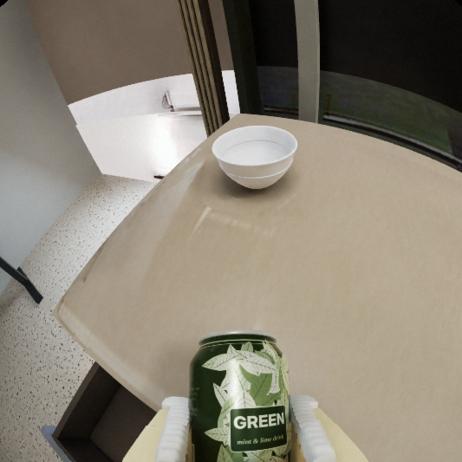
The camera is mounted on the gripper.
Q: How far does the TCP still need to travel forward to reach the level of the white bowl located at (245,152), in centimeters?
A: 20.0 cm
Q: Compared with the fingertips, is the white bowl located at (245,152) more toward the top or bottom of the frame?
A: Top
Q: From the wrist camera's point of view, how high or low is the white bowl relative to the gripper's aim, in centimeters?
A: 30.3 cm up
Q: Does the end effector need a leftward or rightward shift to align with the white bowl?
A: Right
